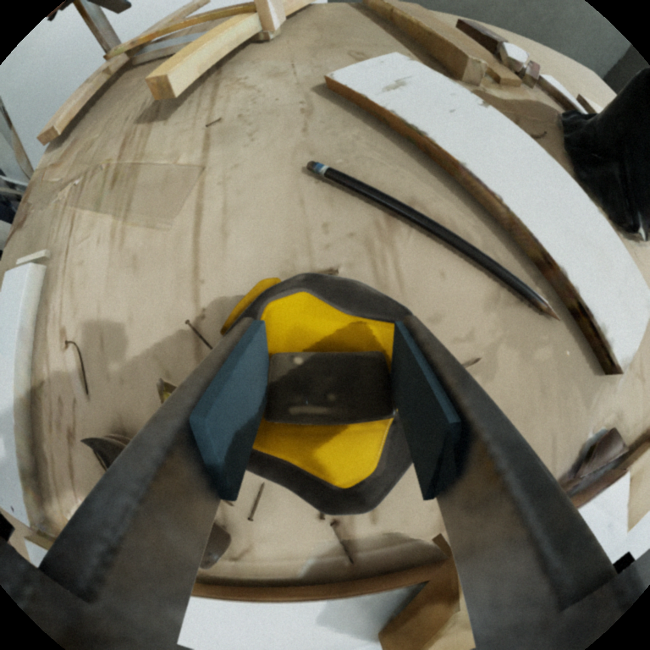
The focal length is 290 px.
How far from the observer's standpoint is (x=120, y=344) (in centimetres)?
14.0

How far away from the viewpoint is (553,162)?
0.148m

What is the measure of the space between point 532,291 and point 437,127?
0.126m

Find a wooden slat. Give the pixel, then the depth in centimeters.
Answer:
(239, 11), 17.9 centimeters

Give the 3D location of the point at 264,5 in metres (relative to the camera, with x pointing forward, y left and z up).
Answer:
(0.172, 0.068, 0.362)

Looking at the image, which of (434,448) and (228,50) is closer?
(434,448)

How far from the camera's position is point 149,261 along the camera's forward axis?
0.153 m

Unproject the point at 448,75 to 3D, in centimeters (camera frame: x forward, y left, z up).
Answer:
(20.4, -13.1, 26.6)

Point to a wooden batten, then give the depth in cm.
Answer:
[457,58], 18.4 cm

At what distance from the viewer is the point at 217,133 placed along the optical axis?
0.179m

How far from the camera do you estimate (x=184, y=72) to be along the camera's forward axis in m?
0.154

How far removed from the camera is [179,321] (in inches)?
5.63

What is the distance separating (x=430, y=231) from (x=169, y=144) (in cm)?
21.3

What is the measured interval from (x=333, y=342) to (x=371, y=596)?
0.123 meters

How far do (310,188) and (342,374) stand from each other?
12.7 centimetres

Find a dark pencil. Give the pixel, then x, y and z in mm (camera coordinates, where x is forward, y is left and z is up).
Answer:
(470, 250), at (143, -82, 42)

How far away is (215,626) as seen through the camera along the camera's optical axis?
8.3cm

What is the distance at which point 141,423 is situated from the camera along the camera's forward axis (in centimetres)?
13.0

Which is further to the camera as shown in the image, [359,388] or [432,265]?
[432,265]

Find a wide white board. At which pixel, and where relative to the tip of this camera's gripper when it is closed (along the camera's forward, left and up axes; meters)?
(493, 170), offset (0.064, -0.108, 0.108)

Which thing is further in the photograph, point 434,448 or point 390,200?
point 390,200
